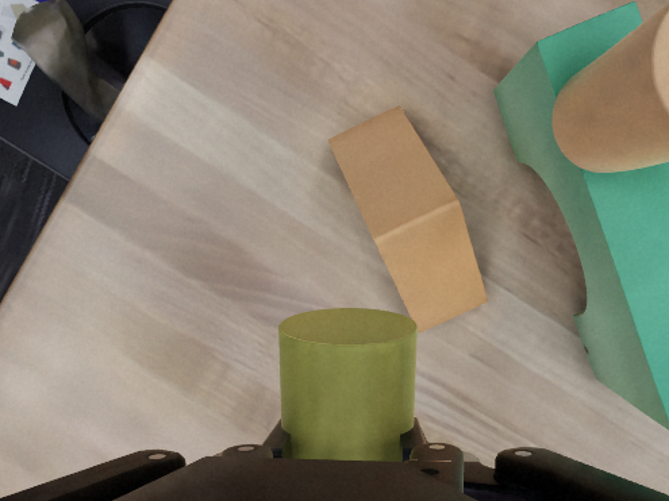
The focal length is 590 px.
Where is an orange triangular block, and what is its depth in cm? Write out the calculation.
Position in the image: (426, 285)
Endpoints: (368, 120), (461, 314)
Size in the image = √((461 - 368)² + (314 - 120)²) = 215 px
True size ≈ 10.2 cm
Distance from the camera = focal length · true size / size in the image = 590 · 10.2 / 215 = 28.0 cm
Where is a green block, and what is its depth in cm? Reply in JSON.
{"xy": [668, 327], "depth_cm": 21.5}
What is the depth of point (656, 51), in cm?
13.0
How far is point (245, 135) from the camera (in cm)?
28.1
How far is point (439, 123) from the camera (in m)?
0.280
